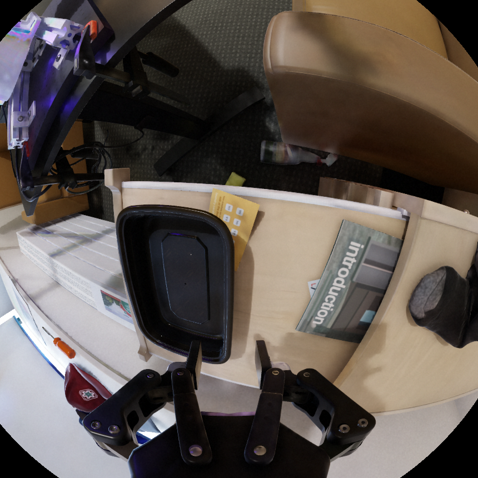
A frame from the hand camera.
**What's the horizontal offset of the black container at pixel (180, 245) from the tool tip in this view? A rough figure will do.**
Left 6 centimetres.

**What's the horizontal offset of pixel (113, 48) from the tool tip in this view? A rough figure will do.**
Left 15 centimetres.

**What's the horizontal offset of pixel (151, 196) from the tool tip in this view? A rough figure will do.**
Left 10 centimetres.

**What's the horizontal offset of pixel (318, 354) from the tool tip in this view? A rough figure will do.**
Right 13 centimetres.

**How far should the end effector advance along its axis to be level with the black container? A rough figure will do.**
11 centimetres.

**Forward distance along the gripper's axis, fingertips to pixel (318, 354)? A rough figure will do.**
9 centimetres.

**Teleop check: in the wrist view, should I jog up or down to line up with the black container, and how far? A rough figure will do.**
Up 7 centimetres.

